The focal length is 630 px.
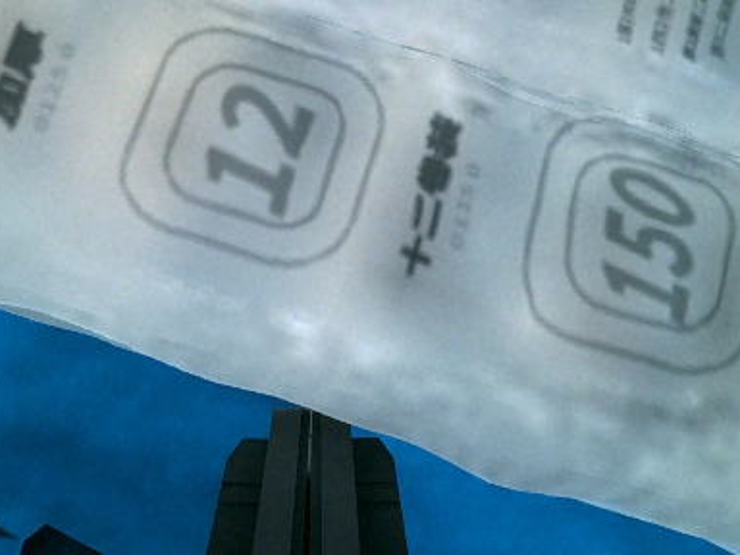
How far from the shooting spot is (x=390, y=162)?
89 millimetres

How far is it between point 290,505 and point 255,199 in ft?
0.143

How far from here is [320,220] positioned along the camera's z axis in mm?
86

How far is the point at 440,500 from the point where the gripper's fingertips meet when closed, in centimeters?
6.3

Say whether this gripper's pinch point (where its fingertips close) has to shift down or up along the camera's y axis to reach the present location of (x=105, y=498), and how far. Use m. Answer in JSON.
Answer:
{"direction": "down", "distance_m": 0.019}

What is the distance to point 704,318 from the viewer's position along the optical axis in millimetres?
91

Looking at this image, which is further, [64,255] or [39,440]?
[39,440]

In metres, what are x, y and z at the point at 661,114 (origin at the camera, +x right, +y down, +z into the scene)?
(0.043, -0.024, 0.097)

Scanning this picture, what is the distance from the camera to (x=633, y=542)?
0.162m

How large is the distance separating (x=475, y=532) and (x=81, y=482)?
0.320 ft

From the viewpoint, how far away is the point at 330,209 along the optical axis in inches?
3.41

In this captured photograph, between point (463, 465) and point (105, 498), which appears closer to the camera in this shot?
point (463, 465)

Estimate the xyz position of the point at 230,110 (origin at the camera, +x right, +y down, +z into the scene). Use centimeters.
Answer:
(-2.0, -2.3, 8.7)

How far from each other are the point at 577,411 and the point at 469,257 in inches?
0.97

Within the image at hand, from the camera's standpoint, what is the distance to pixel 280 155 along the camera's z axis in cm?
8.7

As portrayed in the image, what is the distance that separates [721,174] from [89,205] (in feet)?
0.299

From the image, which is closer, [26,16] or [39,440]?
[26,16]

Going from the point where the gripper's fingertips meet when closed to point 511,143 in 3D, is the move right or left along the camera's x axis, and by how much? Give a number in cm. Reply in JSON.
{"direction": "right", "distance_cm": 3.1}

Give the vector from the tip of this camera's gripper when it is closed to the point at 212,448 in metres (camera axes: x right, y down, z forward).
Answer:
(-0.030, 0.010, 0.050)

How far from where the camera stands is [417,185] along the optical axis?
0.089m

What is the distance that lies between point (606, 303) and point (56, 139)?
0.257 feet

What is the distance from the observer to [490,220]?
90 millimetres

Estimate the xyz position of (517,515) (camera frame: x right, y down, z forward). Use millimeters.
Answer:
(37, 60, 161)

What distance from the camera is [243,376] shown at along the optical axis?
0.085 m

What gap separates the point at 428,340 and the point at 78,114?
0.057 m
